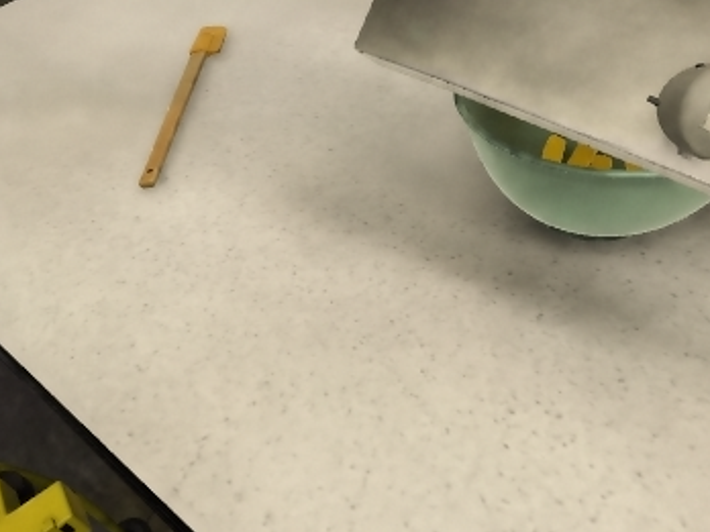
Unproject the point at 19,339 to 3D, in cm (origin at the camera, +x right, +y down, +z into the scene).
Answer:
(-20.9, 4.5, 35.1)

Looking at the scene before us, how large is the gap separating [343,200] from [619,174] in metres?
0.197

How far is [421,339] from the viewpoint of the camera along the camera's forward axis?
30.0 centimetres

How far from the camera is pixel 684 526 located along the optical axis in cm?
22.2

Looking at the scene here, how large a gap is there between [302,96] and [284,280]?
0.221 metres

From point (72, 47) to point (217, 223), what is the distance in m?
0.440

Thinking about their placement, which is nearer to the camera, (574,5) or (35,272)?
(574,5)

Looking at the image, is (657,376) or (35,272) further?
(35,272)

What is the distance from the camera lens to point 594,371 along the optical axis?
10.66 inches

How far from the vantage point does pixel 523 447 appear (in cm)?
25.3

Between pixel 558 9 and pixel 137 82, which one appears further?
pixel 137 82

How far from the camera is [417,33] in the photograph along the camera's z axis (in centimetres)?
16.1

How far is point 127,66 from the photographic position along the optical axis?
0.603 meters

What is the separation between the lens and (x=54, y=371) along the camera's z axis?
32.9 cm

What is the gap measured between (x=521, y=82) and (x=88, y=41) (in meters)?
0.685

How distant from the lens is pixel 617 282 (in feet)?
0.993

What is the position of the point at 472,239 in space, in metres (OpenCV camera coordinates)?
(0.073, -0.017, 0.342)
